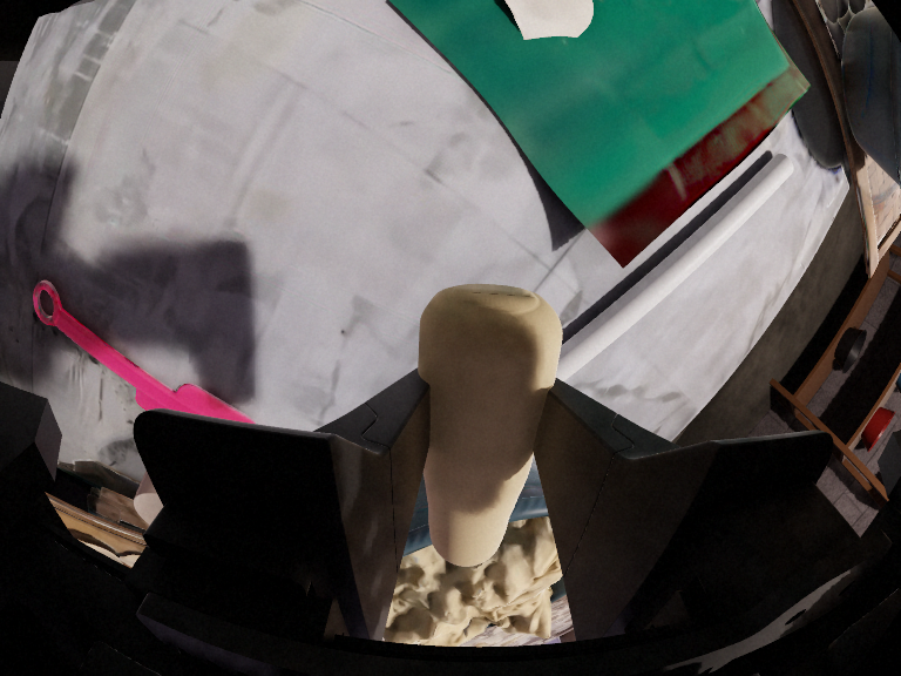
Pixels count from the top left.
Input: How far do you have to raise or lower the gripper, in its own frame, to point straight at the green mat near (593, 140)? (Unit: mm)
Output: up: 87 millimeters
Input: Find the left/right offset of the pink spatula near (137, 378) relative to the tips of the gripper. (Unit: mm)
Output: left: 212 millimeters
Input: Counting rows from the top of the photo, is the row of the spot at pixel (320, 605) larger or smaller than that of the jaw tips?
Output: larger
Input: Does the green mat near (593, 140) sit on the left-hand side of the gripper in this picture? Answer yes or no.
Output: no
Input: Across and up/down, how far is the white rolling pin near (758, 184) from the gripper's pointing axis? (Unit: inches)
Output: right: 8.6 inches, then up: 3.3 inches
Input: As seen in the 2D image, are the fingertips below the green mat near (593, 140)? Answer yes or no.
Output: yes
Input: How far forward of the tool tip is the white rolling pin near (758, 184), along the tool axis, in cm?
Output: roughly 14.2 centimeters
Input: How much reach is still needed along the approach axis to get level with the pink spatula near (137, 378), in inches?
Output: roughly 2.6 inches
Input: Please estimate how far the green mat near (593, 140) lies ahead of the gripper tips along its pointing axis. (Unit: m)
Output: roughly 0.115 meters
